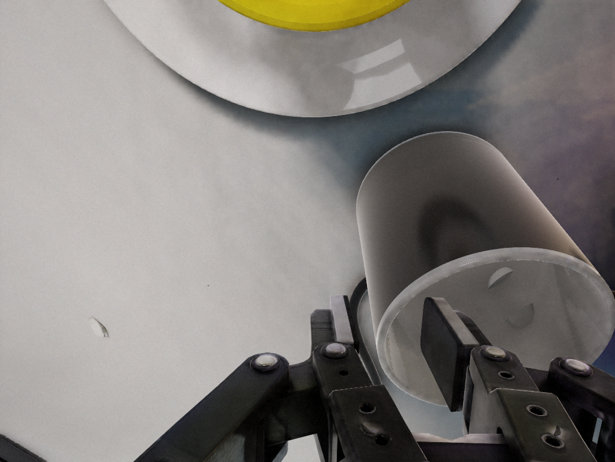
Q1. Of pixel (310, 237) and pixel (483, 189), which one is farther from the camera?
A1. pixel (310, 237)

Q2. How far does the camera sit from pixel (62, 422)? In centimeters, please. Number only.
A2. 38.9

Q3. camera to pixel (8, 384) distance pls
In centimeters, please. Number only.
A3. 35.8

Q4. If I'm looking through this camera, how far away is pixel (63, 141)? In centimeters, please. Number only.
A4. 23.4

Q5. Do you think pixel (539, 305) or pixel (59, 378) is closer to the camera?
A5. pixel (539, 305)

